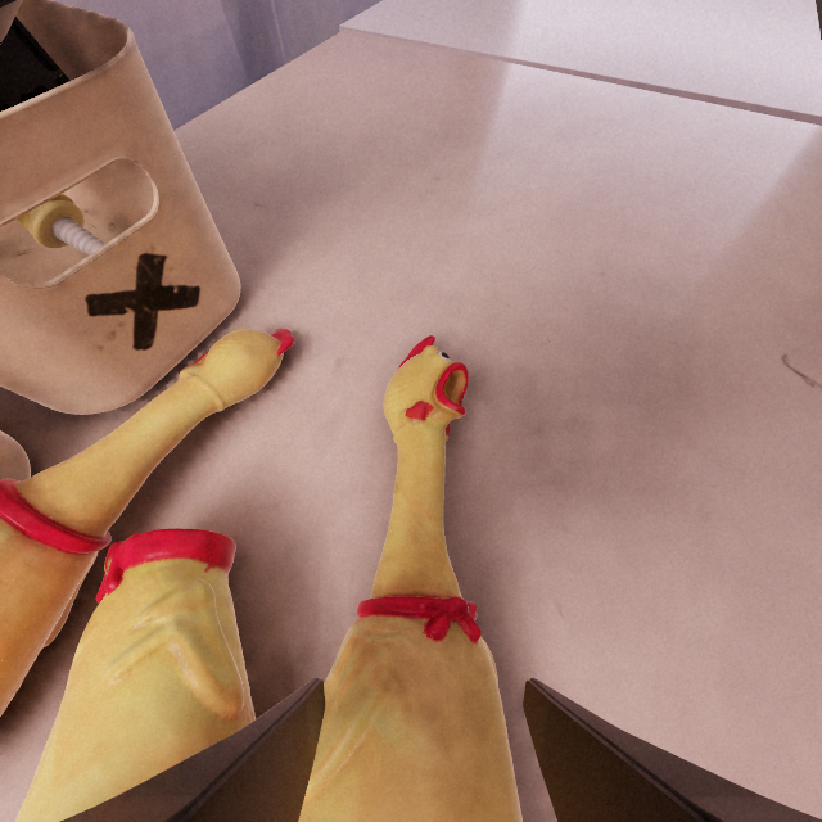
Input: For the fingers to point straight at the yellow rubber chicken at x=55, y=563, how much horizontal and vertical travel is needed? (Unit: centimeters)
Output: left by 15.3 and up by 0.6
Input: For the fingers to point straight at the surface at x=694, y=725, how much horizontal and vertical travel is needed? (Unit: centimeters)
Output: right by 12.4 and down by 7.2
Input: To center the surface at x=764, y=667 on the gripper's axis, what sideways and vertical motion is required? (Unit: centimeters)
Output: right by 16.7 and down by 5.7
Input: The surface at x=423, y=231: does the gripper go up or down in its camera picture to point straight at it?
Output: up
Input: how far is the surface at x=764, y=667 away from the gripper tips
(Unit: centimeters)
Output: 18.3
